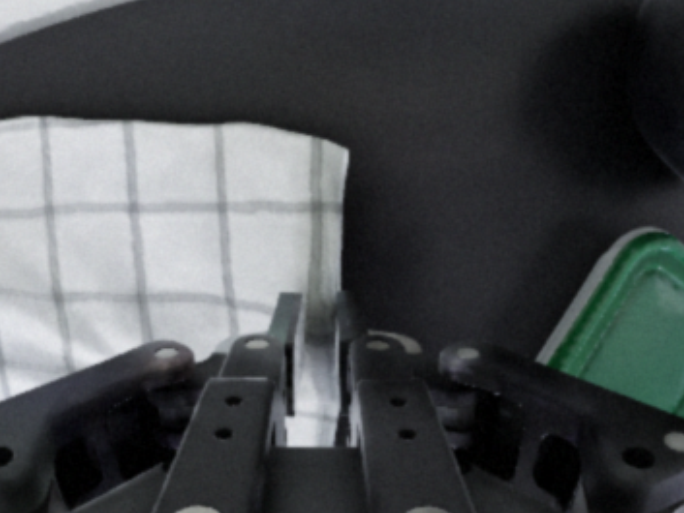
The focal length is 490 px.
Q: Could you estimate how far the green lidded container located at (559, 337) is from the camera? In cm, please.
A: About 16.4 cm.
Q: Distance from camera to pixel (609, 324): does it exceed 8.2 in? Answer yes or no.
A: No.
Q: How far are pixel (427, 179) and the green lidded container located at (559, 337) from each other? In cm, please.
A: About 7.7 cm.
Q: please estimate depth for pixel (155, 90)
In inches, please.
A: About 6.8 in.
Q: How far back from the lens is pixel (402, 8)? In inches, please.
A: About 6.7 in.
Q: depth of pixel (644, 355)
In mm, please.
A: About 163 mm.
